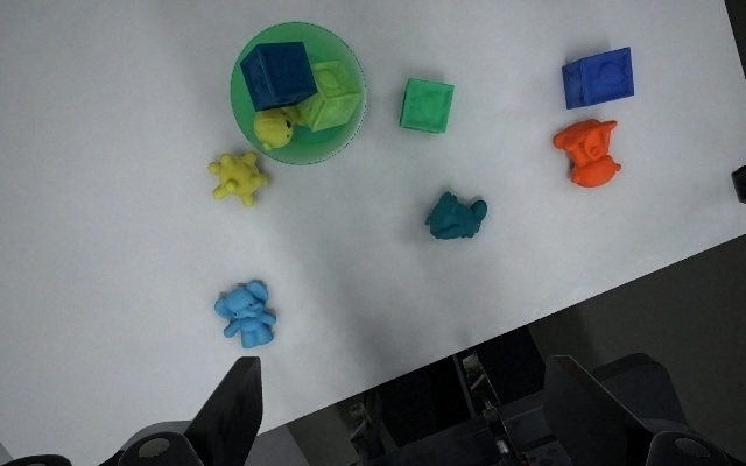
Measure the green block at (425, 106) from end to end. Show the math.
True span ≈ 5.6 cm
Opposite edges: (422, 131), (430, 81)
Apparent span = √((430 - 422)² + (131 - 81)²) = 51 px
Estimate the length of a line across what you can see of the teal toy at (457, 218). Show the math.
True span ≈ 6.6 cm
Opposite edges: (432, 212), (480, 224)
Apparent span = √((480 - 432)² + (224 - 212)²) = 49 px
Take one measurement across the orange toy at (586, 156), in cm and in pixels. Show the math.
True span ≈ 8.2 cm
Opposite edges: (584, 121), (589, 187)
Apparent span = √((589 - 584)² + (187 - 121)²) = 66 px
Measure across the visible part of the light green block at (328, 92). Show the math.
True span ≈ 7.3 cm
Opposite edges: (299, 111), (351, 78)
Apparent span = √((351 - 299)² + (111 - 78)²) = 62 px
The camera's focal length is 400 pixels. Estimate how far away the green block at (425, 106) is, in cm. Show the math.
Depth = focal length × true span / apparent span = 400 × 5.6 / 51 = 43.9 cm
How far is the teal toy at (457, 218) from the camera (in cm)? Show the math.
Depth = focal length × true span / apparent span = 400 × 6.6 / 49 = 53.9 cm
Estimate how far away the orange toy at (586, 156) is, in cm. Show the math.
Depth = focal length × true span / apparent span = 400 × 8.2 / 66 = 49.7 cm
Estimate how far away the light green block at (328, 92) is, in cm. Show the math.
Depth = focal length × true span / apparent span = 400 × 7.3 / 62 = 47.1 cm
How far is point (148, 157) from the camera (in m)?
0.538
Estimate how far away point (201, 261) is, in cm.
57.0
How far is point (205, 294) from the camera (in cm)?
58.1
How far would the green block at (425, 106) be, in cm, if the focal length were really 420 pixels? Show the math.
Depth = focal length × true span / apparent span = 420 × 5.6 / 51 = 46.1 cm
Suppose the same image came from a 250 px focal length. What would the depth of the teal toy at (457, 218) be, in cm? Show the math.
Depth = focal length × true span / apparent span = 250 × 6.6 / 49 = 33.7 cm
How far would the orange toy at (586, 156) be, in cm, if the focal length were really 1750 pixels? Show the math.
Depth = focal length × true span / apparent span = 1750 × 8.2 / 66 = 217.4 cm
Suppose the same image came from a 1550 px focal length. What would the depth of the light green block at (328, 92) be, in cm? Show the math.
Depth = focal length × true span / apparent span = 1550 × 7.3 / 62 = 182.5 cm
